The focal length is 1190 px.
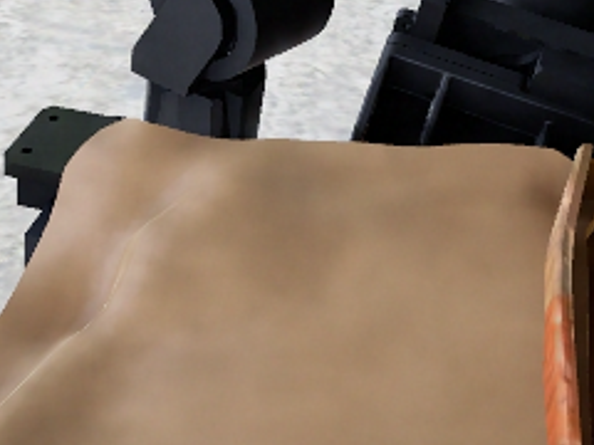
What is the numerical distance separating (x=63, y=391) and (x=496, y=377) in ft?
0.33

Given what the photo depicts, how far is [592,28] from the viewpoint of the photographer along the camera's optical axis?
0.42m

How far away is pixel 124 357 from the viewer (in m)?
0.29

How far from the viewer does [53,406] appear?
10.99 inches

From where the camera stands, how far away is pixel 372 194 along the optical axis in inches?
13.31

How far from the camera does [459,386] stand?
264mm

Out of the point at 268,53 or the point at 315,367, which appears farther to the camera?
the point at 268,53

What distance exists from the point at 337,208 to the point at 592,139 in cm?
11.9

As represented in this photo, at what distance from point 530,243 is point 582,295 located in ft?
0.10

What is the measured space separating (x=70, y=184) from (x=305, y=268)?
92 millimetres

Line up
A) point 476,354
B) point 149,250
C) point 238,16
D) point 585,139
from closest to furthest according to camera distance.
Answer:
point 476,354 < point 149,250 < point 585,139 < point 238,16

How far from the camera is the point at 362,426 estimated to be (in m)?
0.26

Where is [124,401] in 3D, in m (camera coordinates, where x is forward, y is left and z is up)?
(0.281, 0.040, -0.042)

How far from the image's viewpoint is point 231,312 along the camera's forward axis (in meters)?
0.30

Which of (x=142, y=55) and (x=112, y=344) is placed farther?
(x=142, y=55)

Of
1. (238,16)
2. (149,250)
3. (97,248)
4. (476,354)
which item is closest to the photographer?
(476,354)

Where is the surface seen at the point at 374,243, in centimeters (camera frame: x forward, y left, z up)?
(31.7, -2.1, -0.6)

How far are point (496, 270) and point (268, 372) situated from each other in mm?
64

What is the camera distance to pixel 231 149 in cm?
36.3

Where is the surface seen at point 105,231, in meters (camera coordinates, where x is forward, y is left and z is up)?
(0.346, 0.056, -0.002)

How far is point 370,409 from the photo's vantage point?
0.861ft

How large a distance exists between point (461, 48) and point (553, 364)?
0.19m

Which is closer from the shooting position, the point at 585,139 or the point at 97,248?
the point at 97,248
